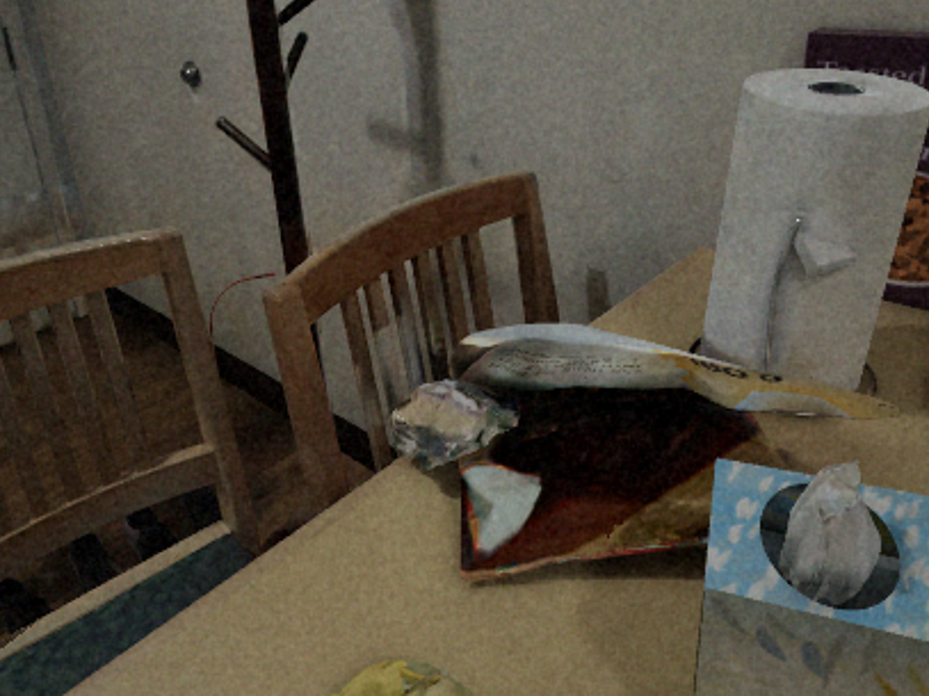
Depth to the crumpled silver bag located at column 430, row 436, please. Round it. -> 27 inches
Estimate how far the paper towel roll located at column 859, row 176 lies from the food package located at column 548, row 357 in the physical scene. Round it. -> 11 inches
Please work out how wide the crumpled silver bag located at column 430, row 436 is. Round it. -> 3 inches
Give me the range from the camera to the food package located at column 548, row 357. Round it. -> 24 inches
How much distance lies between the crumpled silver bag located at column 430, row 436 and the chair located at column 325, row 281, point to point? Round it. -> 10 inches
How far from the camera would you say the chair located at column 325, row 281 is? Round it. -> 35 inches
